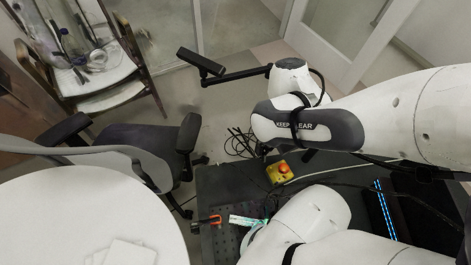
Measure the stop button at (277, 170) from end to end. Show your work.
Physical size ~ 8.4 cm
Opposite edges: (274, 163), (284, 183)
Size in pixels = sqrt((284 - 274)**2 + (183 - 163)**2) = 22 px
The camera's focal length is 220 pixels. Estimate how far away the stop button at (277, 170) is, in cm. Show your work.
Depth = focal length * physical size / size in pixels = 220 * 8.4 / 22 = 84.0 cm
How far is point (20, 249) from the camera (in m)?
0.685
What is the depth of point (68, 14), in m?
1.232
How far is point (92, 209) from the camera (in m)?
0.757
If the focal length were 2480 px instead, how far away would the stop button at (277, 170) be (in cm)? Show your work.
Depth = focal length * physical size / size in pixels = 2480 * 8.4 / 22 = 946.9 cm
